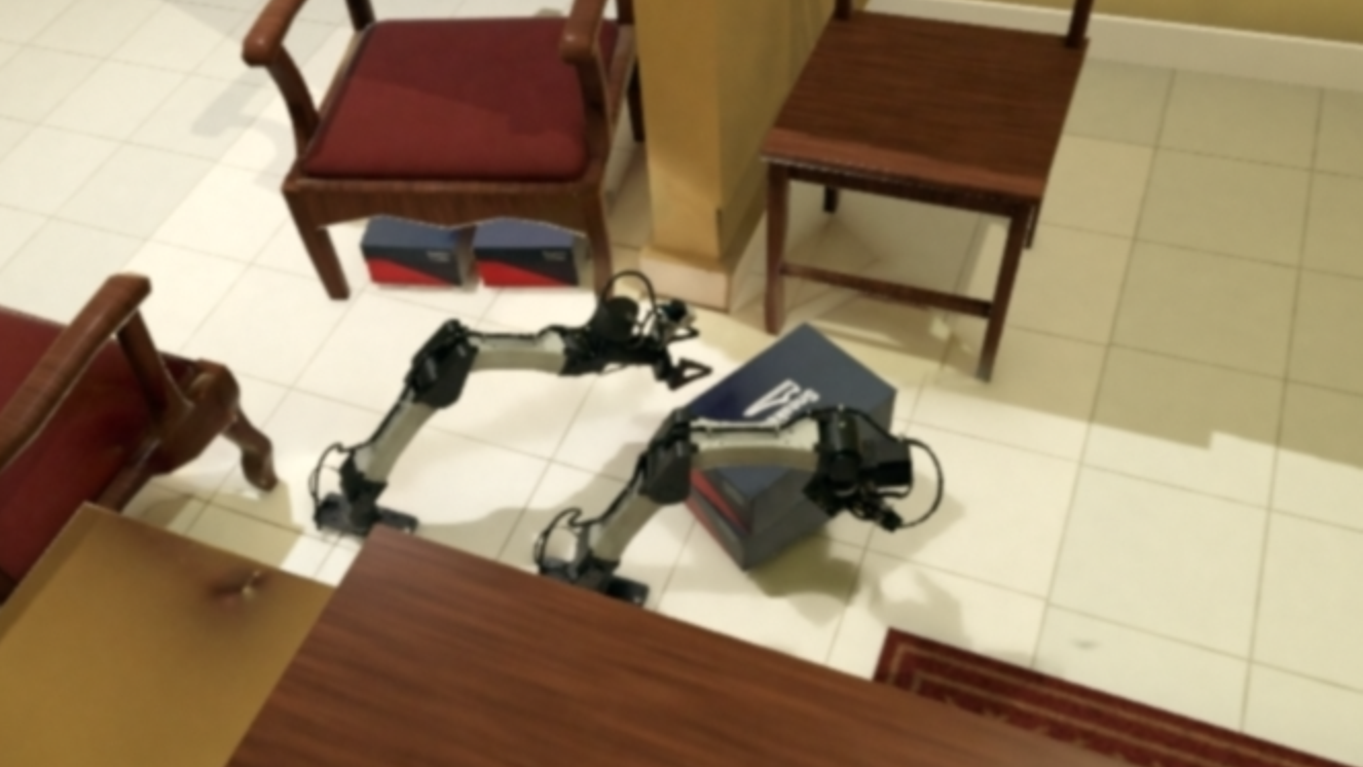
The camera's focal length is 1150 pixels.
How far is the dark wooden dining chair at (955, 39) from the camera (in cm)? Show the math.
Actual span ≈ 45.4 cm
Edge pixels: (830, 12), (1081, 68)
Span in the image = √((1081 - 830)² + (68 - 12)²) = 257 px
Depth = focal length × actual span / span in the image = 1150 × 45.4 / 257 = 203.2 cm
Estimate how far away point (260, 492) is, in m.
2.234
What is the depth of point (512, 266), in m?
2.434
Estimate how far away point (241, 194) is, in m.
2.798
